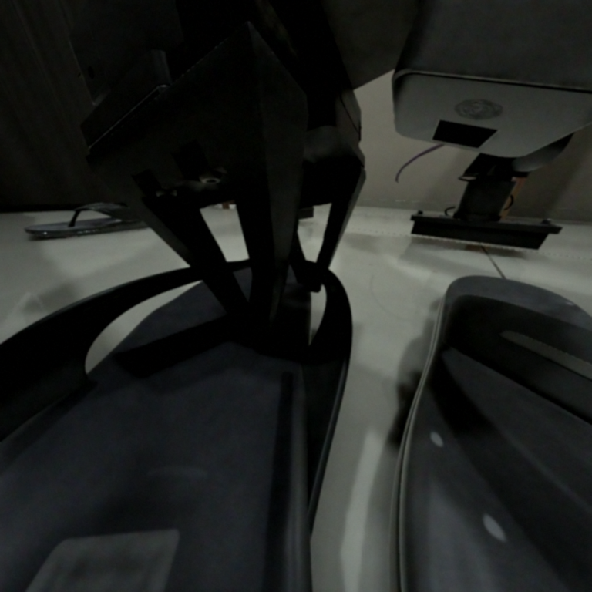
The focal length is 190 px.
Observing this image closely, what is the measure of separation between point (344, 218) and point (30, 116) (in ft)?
3.711

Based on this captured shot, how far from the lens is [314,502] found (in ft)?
0.138

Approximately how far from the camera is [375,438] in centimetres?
7.6

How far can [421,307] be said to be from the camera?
16.5cm

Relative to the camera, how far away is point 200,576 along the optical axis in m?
0.036

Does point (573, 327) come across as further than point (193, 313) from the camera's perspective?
No

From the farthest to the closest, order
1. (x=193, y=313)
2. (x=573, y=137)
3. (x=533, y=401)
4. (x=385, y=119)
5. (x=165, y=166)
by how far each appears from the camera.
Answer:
(x=385, y=119) > (x=573, y=137) > (x=193, y=313) > (x=533, y=401) > (x=165, y=166)

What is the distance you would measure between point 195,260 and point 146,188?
0.026m

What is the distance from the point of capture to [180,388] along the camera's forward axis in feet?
0.242

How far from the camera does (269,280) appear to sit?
2.45 inches

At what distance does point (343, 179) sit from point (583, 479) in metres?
0.146

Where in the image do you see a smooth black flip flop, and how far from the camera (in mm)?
(117,214), 380 mm

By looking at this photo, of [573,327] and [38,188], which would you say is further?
[38,188]

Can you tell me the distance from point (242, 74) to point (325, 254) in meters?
0.098

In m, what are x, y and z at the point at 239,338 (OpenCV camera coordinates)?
(-0.031, 0.023, 0.102)

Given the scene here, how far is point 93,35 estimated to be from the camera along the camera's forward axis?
46 mm

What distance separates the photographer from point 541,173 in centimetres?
86.7

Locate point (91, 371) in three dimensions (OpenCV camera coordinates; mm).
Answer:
(-84, 31, 76)
